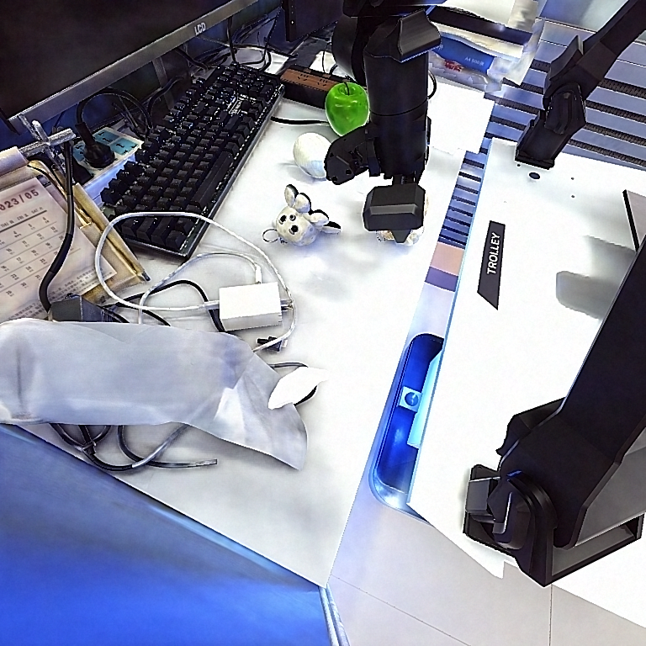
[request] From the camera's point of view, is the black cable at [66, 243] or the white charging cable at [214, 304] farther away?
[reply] the white charging cable
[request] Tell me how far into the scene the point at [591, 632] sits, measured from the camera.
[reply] around 0.829 m
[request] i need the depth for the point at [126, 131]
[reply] around 0.551 m
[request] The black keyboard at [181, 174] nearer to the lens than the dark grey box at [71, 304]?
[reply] no
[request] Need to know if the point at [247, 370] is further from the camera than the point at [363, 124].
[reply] no
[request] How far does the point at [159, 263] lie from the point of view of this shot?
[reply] around 0.415 m
